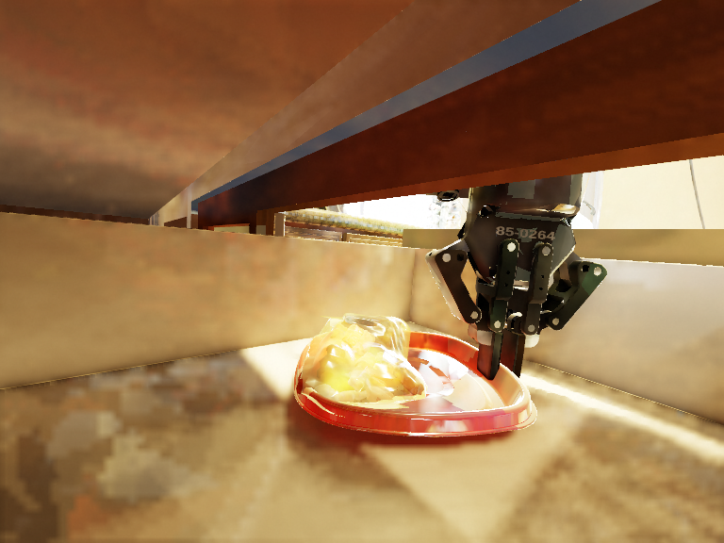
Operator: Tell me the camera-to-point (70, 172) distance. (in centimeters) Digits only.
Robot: 23.2
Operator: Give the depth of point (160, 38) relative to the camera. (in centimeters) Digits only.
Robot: 6.4
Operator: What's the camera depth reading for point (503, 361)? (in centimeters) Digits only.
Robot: 22.1
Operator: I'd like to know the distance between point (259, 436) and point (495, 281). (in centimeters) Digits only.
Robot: 17.8
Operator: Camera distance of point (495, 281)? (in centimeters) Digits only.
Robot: 20.1
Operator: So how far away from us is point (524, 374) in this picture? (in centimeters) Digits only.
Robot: 24.0
